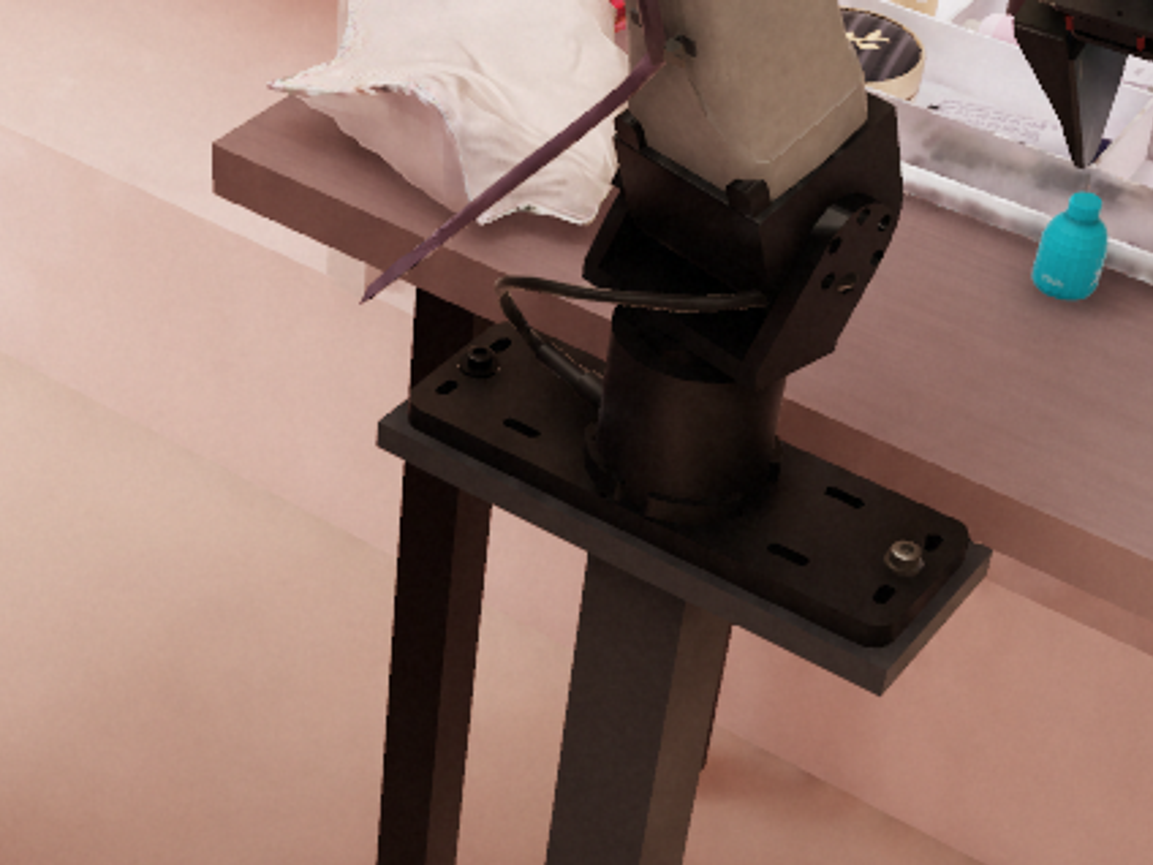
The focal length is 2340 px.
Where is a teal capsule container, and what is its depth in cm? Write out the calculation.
Position in the image: (1056, 265)
Edge pixels: (1059, 298), (1080, 223)
Size in the image = sqrt((1080 - 1059)**2 + (298 - 223)**2) = 78 px
Physical size ~ 3.2 cm
Depth = focal length * physical size / size in the image = 2340 * 3.2 / 78 = 96.0 cm
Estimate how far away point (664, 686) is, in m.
0.872
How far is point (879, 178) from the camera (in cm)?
75.7
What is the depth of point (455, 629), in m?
1.281
